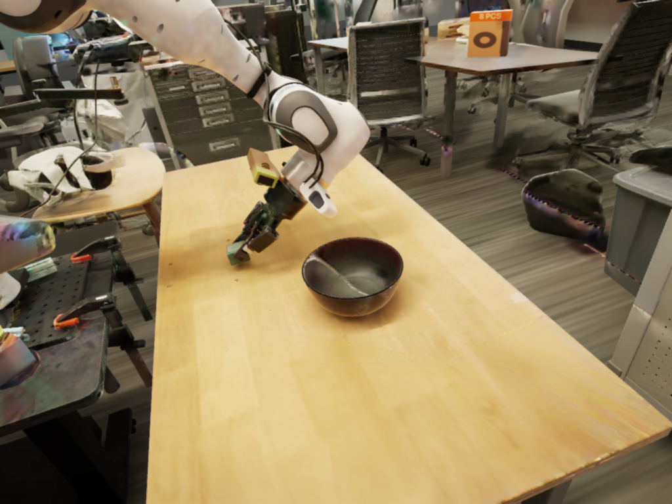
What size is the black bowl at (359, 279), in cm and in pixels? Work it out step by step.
Physical size ≈ 16.5 cm
Edge pixels: (302, 276), (400, 276)
Size in pixels = 400 - 302 = 98 px
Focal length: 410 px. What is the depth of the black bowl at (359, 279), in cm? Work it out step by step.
Distance from the camera = focal length · physical size / size in pixels = 410 · 16.5 / 98 = 69.0 cm
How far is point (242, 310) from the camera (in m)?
0.721
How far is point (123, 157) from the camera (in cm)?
178.7
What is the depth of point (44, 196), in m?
1.415
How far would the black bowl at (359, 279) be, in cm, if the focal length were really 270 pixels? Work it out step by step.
Distance from the camera = focal length · physical size / size in pixels = 270 · 16.5 / 98 = 45.5 cm
